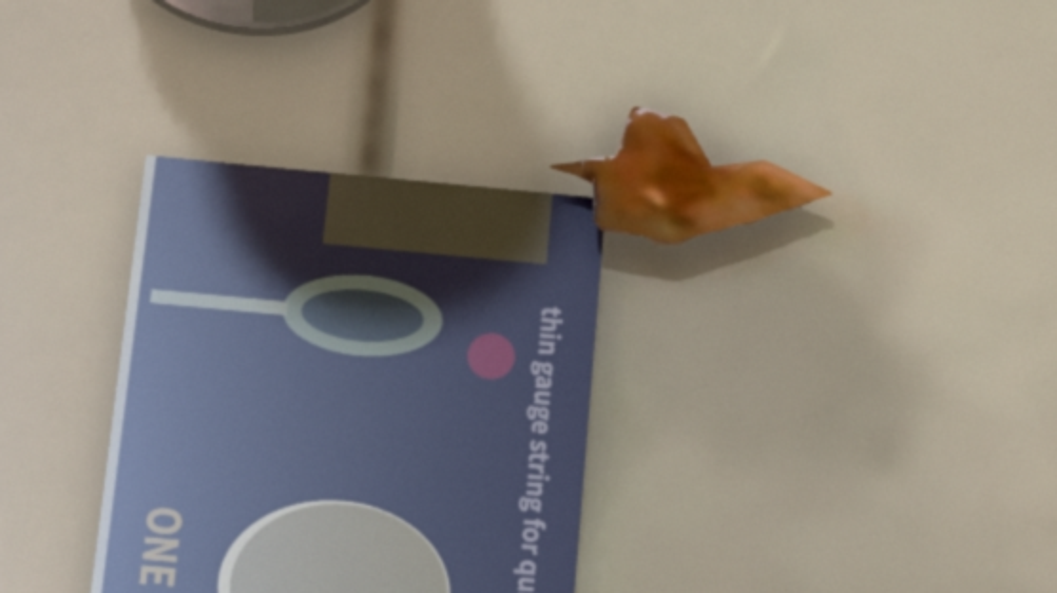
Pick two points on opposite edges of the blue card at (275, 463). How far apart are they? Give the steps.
Physical size ≈ 9.4 cm
Endpoints: (108, 448), (583, 491)
Apparent size = √((583 - 108)² + (491 - 448)²) = 477 px
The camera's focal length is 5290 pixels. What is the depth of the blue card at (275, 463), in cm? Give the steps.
Depth = focal length · physical size / apparent size = 5290 · 9.4 / 477 = 104.2 cm
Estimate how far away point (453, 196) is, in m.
1.070
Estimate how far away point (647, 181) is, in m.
1.066
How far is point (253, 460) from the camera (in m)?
1.040
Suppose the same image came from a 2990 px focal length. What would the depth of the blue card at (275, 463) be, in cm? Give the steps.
Depth = focal length · physical size / apparent size = 2990 · 9.4 / 477 = 58.9 cm
